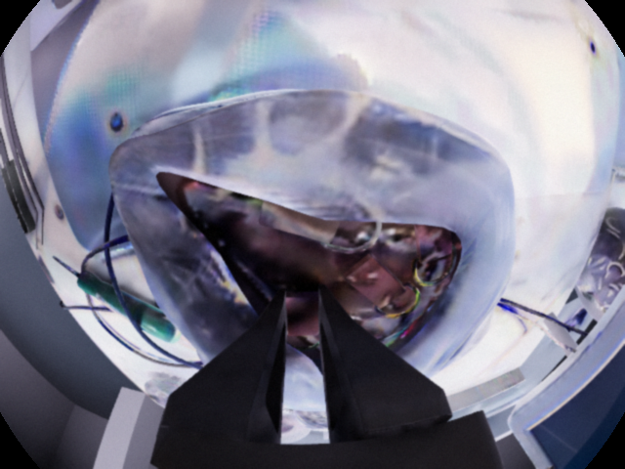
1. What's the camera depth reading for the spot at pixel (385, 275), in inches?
4.1
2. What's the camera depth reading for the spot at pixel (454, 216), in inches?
2.4
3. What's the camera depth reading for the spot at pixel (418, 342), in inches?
3.5
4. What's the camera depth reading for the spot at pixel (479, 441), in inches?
1.1
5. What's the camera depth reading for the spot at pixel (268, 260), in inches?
4.1
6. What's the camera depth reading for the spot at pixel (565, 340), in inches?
6.0
